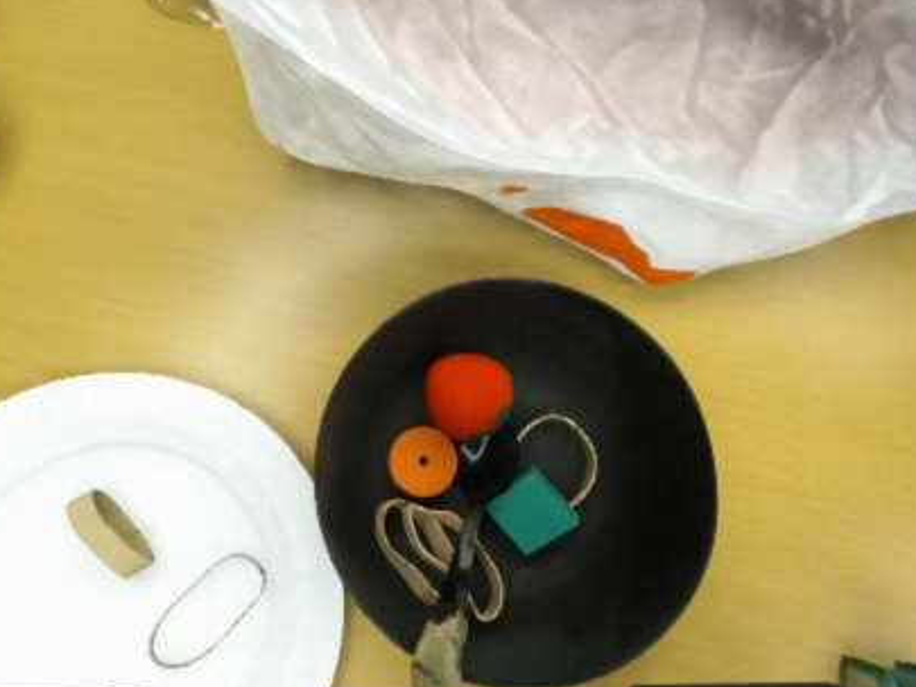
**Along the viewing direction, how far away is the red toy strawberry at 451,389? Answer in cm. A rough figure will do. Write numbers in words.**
Twenty-seven centimetres.

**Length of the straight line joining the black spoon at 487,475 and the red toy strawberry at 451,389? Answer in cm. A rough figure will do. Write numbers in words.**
Six centimetres.

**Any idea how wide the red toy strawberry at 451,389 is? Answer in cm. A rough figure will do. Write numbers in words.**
Four centimetres.

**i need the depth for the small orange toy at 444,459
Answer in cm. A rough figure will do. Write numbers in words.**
Thirty centimetres.

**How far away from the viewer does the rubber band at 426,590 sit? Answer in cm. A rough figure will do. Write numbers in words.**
Twenty-six centimetres.

